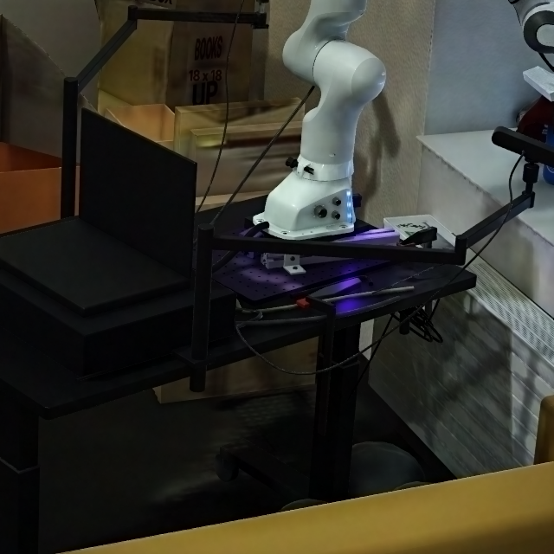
Q: distance from camera to the laptop computer @ (144, 178)? Round it.
A: 13 ft.
Q: How far off is point (1, 39) from whoever took this picture? Round it.
A: 19 ft.
Q: Distance to point (227, 448) exceeds distance to point (334, 549) by how much? Round it.
A: 7 ft.
Q: I want to know how far point (334, 549) is from the laptop computer @ (144, 178). Round it.
A: 4 ft.
Q: How much distance separates the camera from point (186, 321)? Round it.
A: 13 ft.
